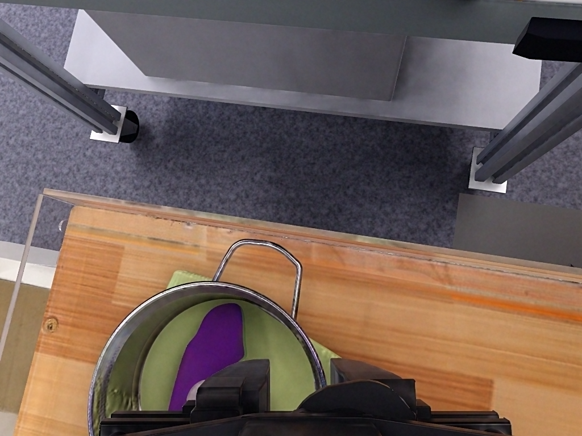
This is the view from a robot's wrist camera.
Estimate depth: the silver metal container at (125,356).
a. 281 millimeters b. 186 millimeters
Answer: b
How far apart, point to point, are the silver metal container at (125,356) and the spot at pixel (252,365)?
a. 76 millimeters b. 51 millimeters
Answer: a
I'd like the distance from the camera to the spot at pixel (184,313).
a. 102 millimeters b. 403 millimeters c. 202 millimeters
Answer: c
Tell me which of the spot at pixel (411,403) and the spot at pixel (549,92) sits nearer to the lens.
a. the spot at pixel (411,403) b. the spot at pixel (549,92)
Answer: a
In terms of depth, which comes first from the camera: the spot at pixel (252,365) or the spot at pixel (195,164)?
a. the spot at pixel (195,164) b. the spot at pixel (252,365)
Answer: b
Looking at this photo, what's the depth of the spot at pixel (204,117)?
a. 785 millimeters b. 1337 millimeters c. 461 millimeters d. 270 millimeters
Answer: a
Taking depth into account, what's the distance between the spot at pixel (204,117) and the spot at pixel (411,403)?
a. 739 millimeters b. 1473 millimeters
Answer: a
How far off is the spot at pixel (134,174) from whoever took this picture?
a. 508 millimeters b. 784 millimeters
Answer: b
